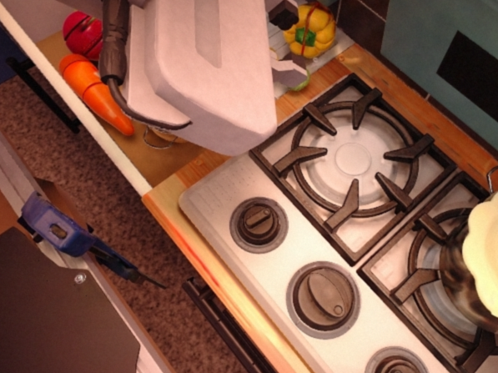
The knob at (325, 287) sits 0.287m from the camera.
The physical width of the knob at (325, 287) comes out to 0.048m.
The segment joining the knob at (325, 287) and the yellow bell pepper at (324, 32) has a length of 0.242m.
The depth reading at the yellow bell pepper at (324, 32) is 0.374m.
